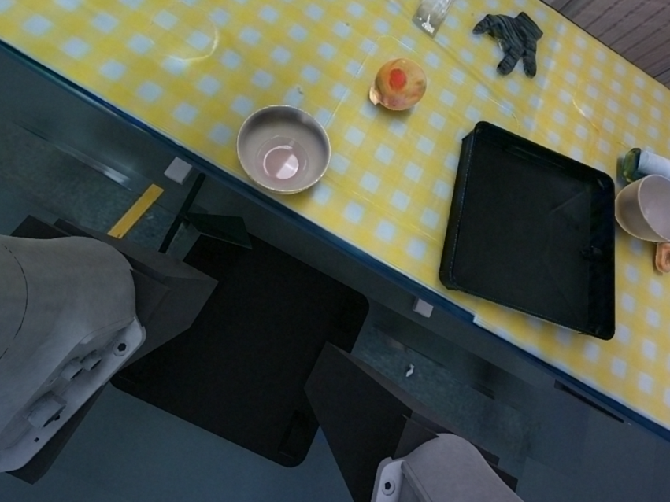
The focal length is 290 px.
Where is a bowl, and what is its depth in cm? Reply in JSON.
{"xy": [268, 158], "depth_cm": 40.4}
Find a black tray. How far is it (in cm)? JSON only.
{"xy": [501, 238], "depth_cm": 46.2}
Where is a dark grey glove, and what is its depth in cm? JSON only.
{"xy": [520, 33], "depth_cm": 56.0}
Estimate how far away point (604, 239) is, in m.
0.478
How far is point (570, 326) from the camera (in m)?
0.412
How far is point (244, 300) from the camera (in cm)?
97.6
